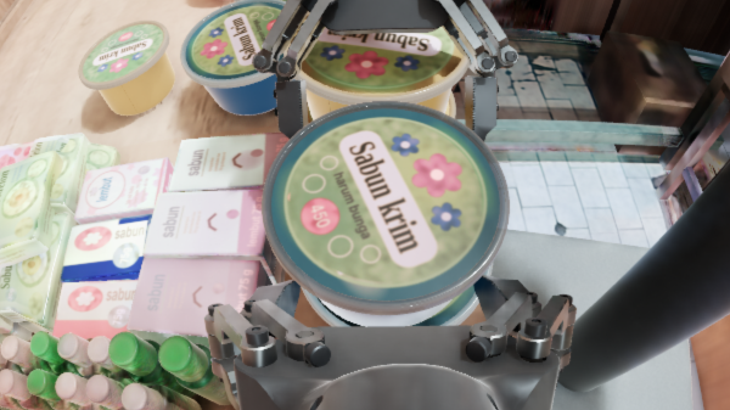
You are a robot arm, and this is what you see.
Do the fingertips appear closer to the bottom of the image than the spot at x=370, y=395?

No.

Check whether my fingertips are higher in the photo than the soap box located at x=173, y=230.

No.

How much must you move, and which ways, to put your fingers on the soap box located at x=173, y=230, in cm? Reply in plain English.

Travel 13.3 cm left, 1.6 cm up and 4.3 cm forward.

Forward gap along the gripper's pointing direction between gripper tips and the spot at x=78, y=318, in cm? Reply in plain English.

2.5 cm more.

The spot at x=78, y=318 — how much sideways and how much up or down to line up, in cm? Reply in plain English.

I'd say 20.6 cm left and 4.0 cm down.

